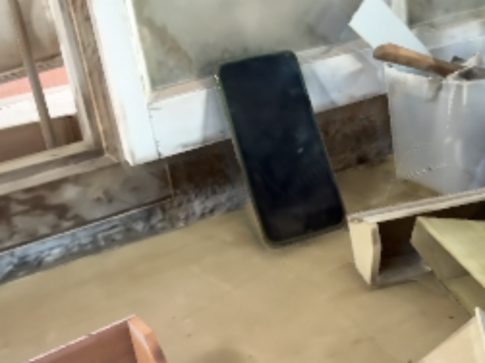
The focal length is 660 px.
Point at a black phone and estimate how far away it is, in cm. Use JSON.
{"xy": [267, 136], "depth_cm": 56.4}
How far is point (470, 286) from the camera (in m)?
0.461
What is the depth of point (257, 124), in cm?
56.3
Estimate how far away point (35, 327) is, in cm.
49.3
